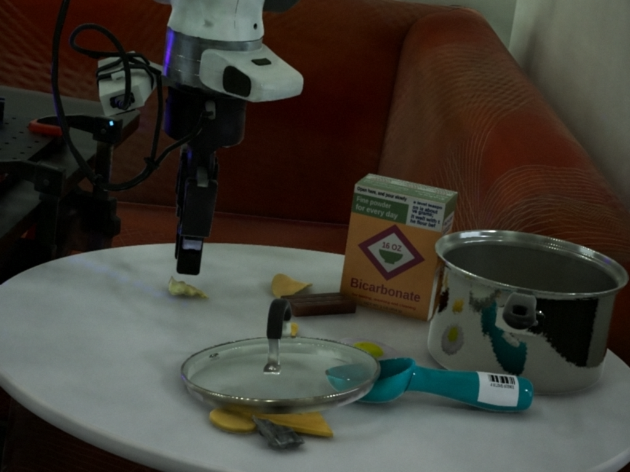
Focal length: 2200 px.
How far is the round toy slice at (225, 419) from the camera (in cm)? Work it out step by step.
Actual size ≈ 3.9 cm
Edges: (209, 417), (255, 425)
Size in pixels = √((255 − 209)² + (425 − 417)²) = 47 px
Distance = focal length × actual size / size in pixels = 2200 × 3.9 / 47 = 182.6 cm
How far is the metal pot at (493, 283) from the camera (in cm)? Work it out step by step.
Actual size ≈ 16.0 cm
Edges: (436, 286), (610, 333)
Size in pixels = √((610 − 436)² + (333 − 286)²) = 180 px
Distance = focal length × actual size / size in pixels = 2200 × 16.0 / 180 = 195.6 cm
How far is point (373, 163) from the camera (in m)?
3.31
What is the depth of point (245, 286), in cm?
211.9
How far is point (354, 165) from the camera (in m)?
3.31
